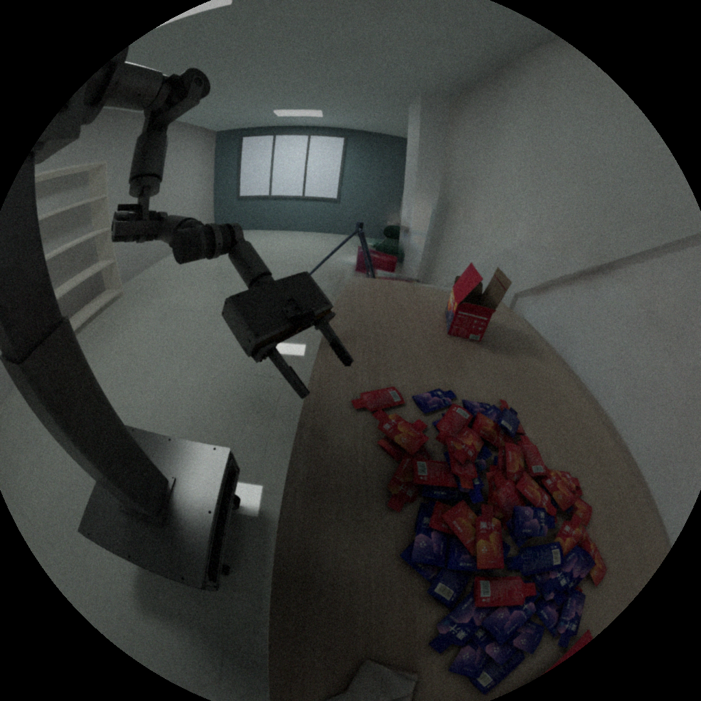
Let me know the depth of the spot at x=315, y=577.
Approx. 308 mm.
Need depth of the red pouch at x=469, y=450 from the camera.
Approx. 488 mm.
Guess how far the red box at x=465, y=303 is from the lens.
Approx. 867 mm.
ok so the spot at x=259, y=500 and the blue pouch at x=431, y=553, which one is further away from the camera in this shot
The spot at x=259, y=500.
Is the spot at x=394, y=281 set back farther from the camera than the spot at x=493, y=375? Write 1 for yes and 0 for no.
1
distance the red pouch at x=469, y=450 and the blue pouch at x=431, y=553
Approx. 235 mm.
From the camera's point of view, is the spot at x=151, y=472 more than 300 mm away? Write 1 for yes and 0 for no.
1
